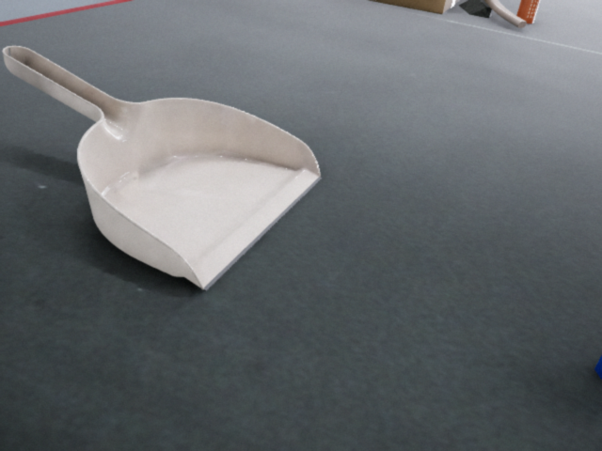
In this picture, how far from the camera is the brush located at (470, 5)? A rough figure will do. 155 centimetres
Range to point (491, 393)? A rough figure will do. 37 centimetres
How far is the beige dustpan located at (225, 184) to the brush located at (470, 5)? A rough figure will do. 125 centimetres
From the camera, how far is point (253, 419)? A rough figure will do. 33 centimetres
